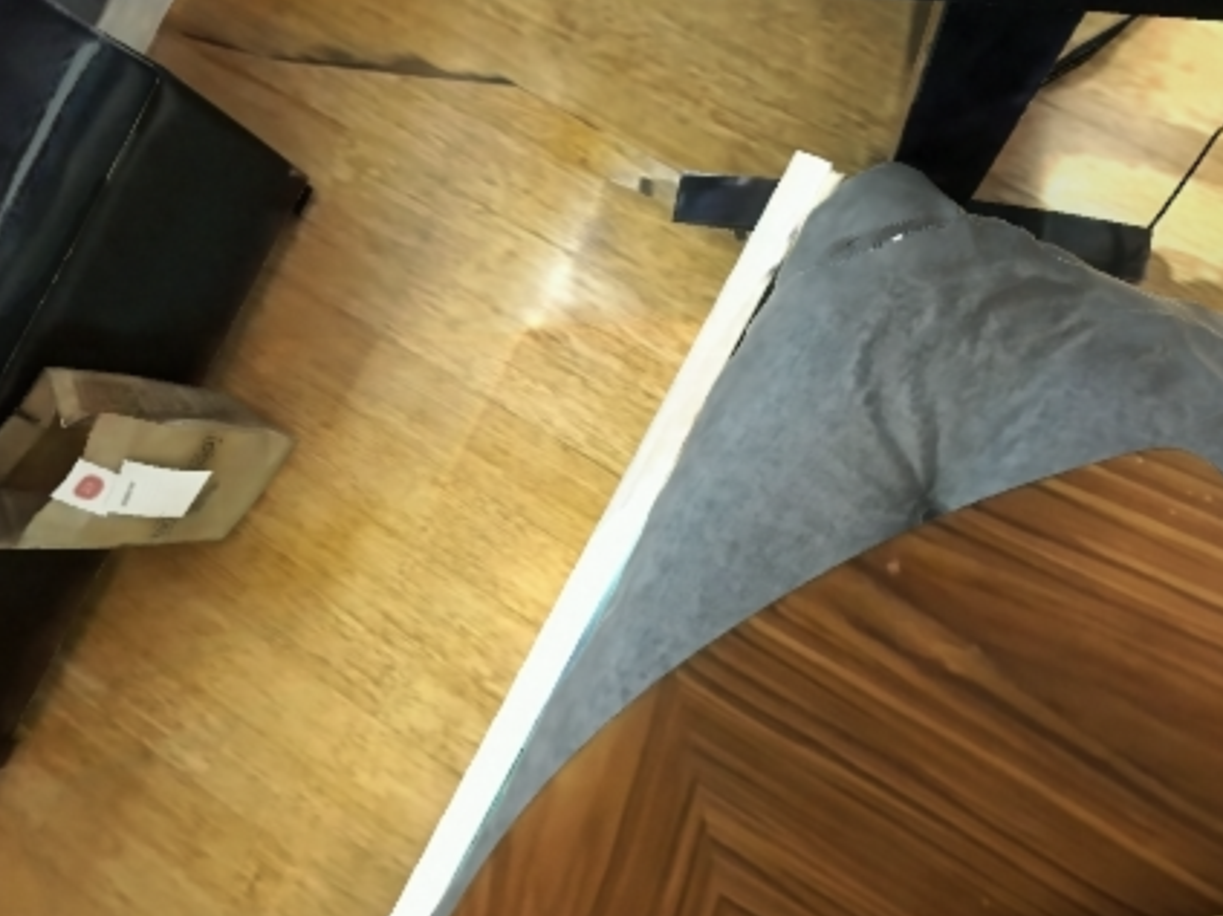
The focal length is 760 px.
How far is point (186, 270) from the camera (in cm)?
116.0
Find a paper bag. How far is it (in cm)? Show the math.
Pixel: (70, 463)
Edges: (128, 376), (128, 545)
Apparent span = 545 - 376 = 169 px
True span ≈ 25.2 cm
Depth = focal length · true span / apparent span = 760 · 25.2 / 169 = 113.3 cm
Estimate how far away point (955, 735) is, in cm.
23.0
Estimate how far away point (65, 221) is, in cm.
96.0
